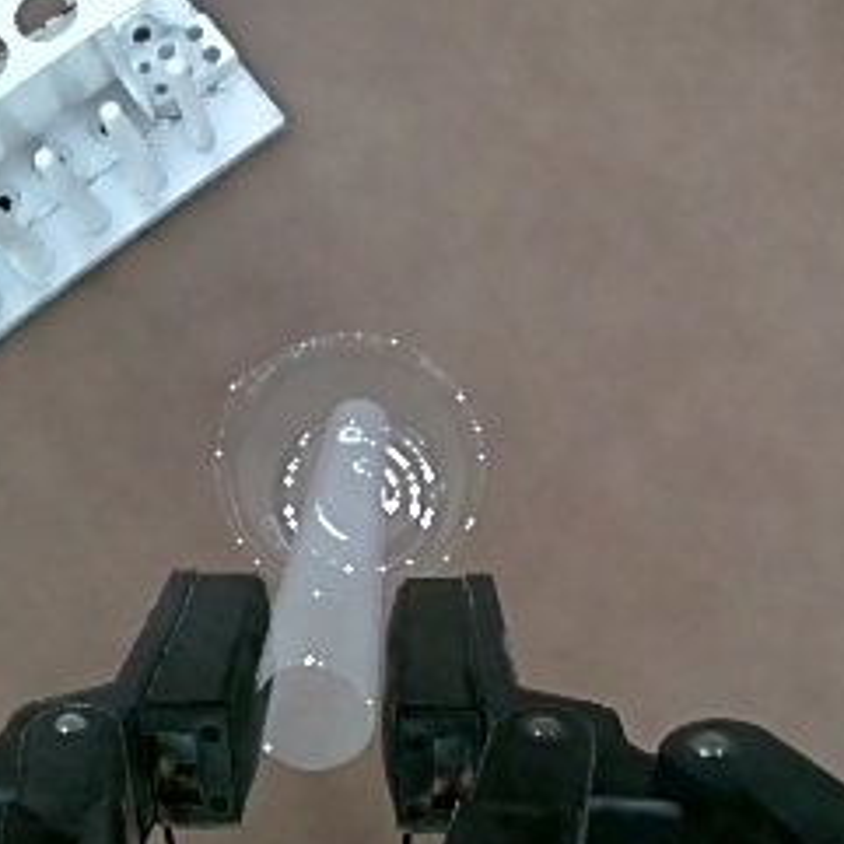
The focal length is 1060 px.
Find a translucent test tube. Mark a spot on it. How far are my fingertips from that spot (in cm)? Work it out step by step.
Where the fingertips would meet: pixel (333, 629), depth ~ 17.0 cm
Translucent test tube: pixel (323, 698), depth ~ 15.9 cm
Forward = object depth - fingertip depth = 15.9 - 17.0 = -1.1 cm
Right of the fingertips ~ -0.1 cm
Down from the fingertips ~ 0.8 cm
Straight-line distance = sqrt(forward**2 + right**2 + down**2) = sqrt((-1.1)**2 + (-0.1)**2 + 0.8**2) = 1.4 cm
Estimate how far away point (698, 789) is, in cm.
10.1
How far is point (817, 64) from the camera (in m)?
0.446
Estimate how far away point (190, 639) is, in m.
0.143
